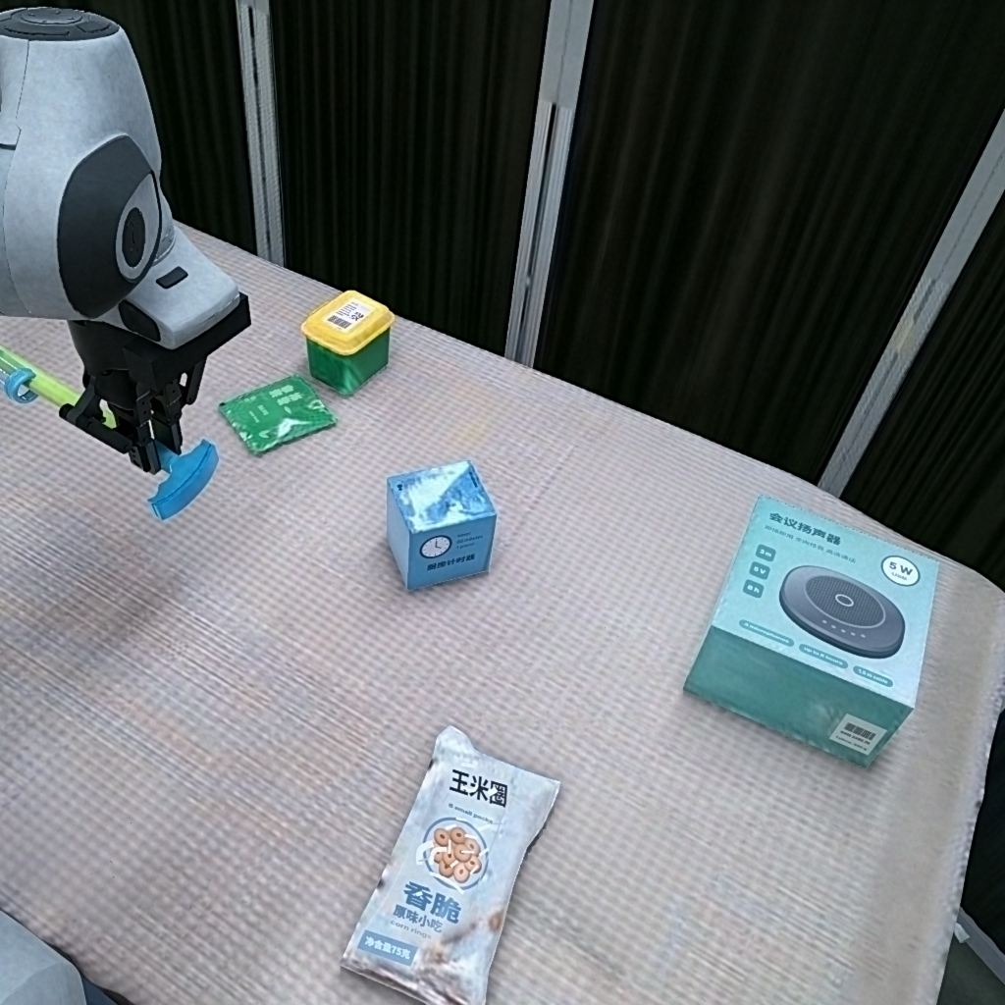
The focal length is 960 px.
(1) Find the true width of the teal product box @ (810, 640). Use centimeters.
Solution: 16.4 centimetres
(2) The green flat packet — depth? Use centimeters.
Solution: 101.0 centimetres
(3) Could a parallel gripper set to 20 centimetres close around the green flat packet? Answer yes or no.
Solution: yes
